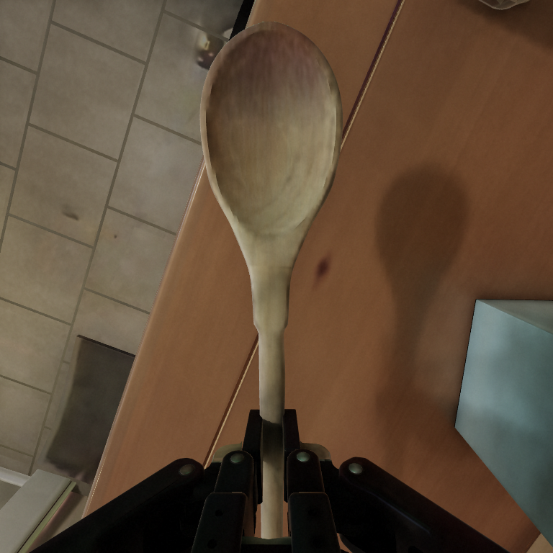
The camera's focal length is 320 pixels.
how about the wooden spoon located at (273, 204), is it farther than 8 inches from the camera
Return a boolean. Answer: False
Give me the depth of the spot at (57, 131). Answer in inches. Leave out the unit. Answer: 41
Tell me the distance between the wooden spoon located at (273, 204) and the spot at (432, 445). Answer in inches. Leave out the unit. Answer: 10
